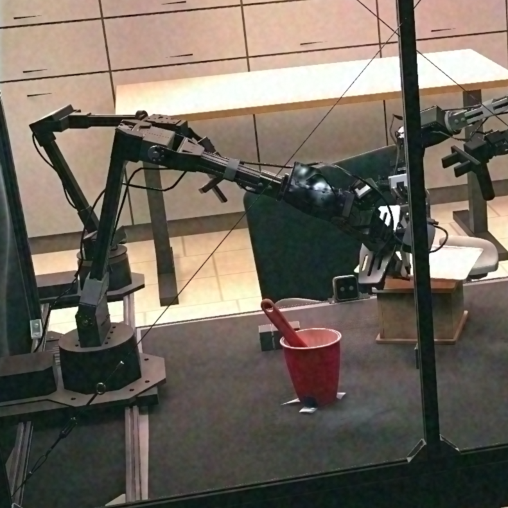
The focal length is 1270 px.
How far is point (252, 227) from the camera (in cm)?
279.2
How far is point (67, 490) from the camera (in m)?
1.83
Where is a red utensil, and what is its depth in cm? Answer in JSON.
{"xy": [295, 338], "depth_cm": 203.0}
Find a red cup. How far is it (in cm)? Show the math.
Location: (315, 390)
Endpoints: (310, 328), (315, 410)
Size in the image = √((315 − 310)² + (410 − 328)²) = 82 px
True size ≈ 13.5 cm
Depth = focal length × true size ÷ size in the image = 1270 × 13.5 ÷ 82 = 209.1 cm
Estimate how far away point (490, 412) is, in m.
1.98
